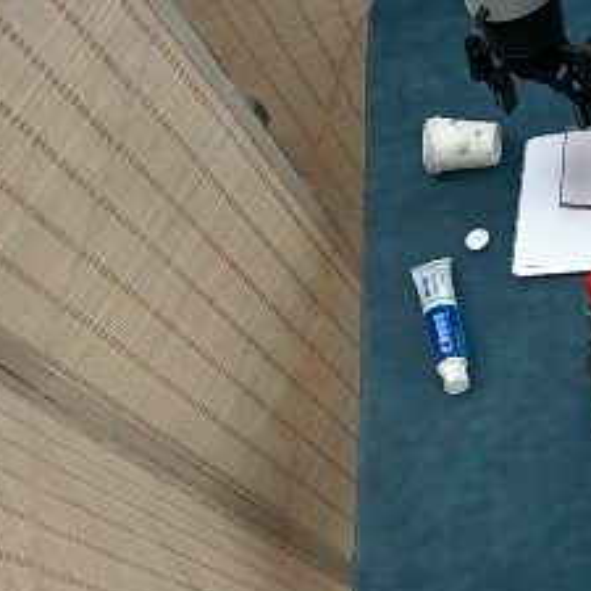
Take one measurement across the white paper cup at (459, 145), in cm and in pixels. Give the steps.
Real size ≈ 9.4 cm
Edges: (431, 145), (501, 145)
Apparent size = 501 − 431 = 70 px
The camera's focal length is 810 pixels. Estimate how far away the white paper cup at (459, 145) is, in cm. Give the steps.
Distance from the camera = focal length × real size / apparent size = 810 × 9.4 / 70 = 108.8 cm
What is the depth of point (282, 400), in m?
1.329
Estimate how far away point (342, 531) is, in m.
1.584
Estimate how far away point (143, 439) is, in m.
1.109
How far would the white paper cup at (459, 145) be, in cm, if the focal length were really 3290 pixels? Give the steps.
Distance from the camera = focal length × real size / apparent size = 3290 × 9.4 / 70 = 441.8 cm
